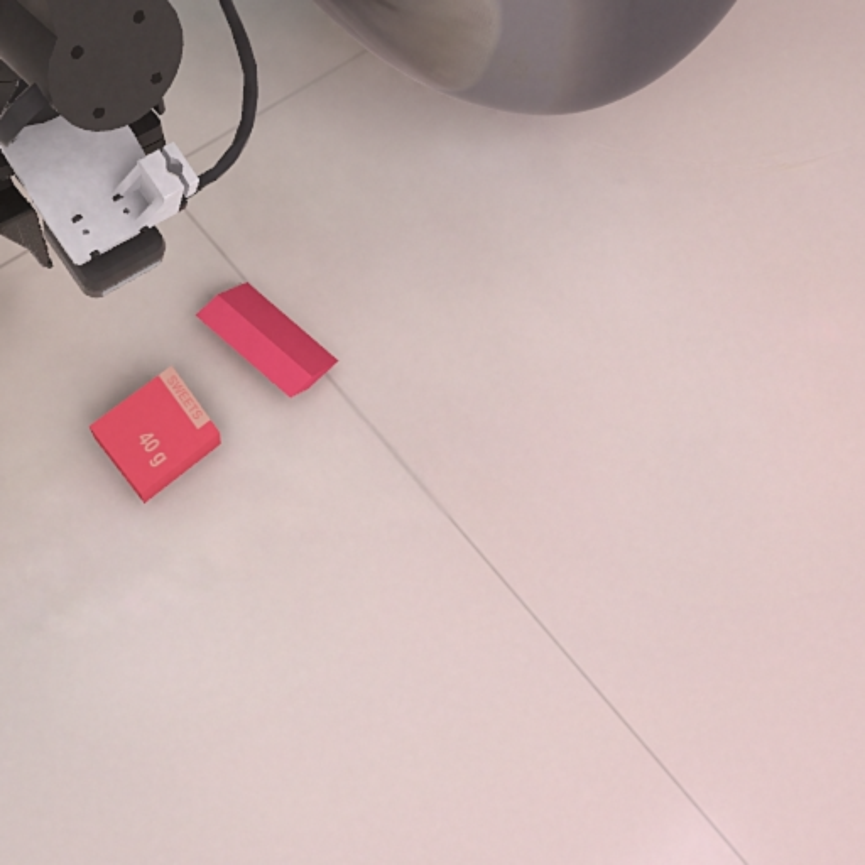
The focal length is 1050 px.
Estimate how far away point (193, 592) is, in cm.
64.4
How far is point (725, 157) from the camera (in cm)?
81.7
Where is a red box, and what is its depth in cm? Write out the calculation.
Location: (169, 440)
Endpoints: (114, 466), (199, 403)
Span in the image = sqrt((199 - 114)^2 + (466 - 403)^2) = 106 px
True span: about 6.4 cm
Depth = focal length * true span / span in the image = 1050 * 6.4 / 106 = 63.4 cm
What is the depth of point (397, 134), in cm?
77.7
